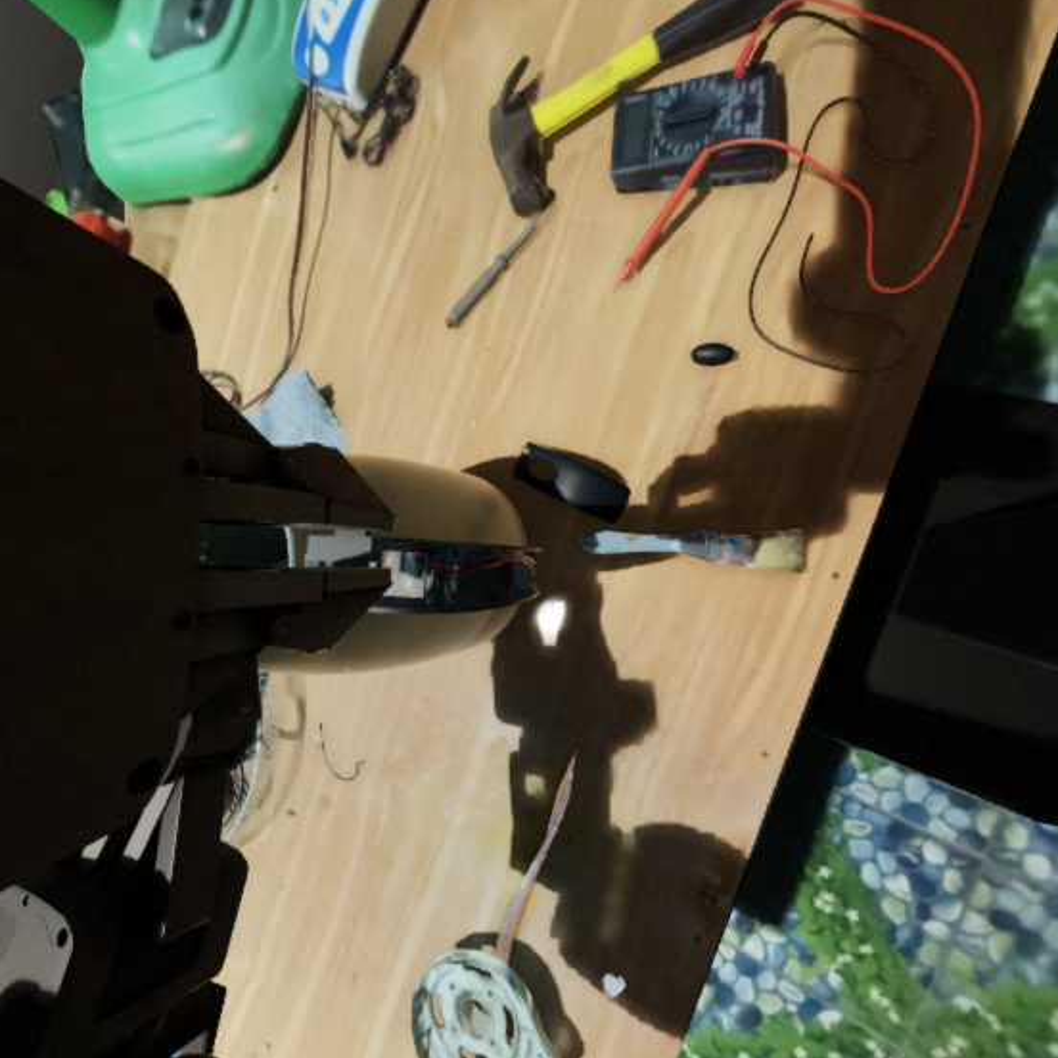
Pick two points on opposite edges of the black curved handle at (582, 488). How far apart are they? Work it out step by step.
Physical size ≈ 9.8 cm
Opposite edges: (519, 456), (624, 509)
Apparent size = √((624 − 519)² + (509 − 456)²) = 118 px
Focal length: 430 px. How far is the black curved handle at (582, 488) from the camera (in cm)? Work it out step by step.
Distance = focal length × physical size ÷ apparent size = 430 × 9.8 ÷ 118 = 35.7 cm
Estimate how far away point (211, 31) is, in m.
0.464
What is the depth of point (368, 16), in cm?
41.0
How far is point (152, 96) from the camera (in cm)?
47.9
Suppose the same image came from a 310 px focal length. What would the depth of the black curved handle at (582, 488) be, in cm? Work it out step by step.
Distance = focal length × physical size ÷ apparent size = 310 × 9.8 ÷ 118 = 25.7 cm
